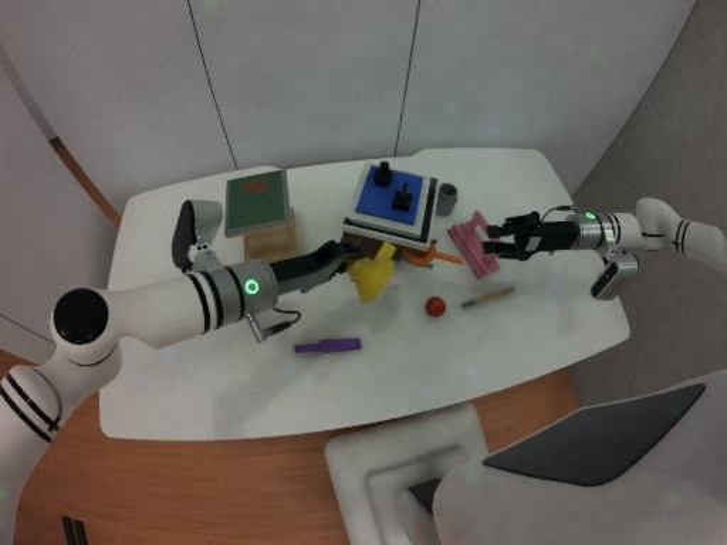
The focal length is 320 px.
Input: depth of the green square panel at x=244, y=207
A. 6.1 in
B. 19.0 in
C. 33.5 in
D. 10.7 in
Output: B. 19.0 in
Input: Need depth of the orange container at x=421, y=260 from the camera.
A. 28.9 in
B. 8.9 in
C. 13.1 in
D. 19.5 in
Output: D. 19.5 in
Input: Is the funnel at x=371, y=278 nearer to the point the photo was taken from than the rack at x=462, y=237?
A. No
B. Yes
Output: B. Yes
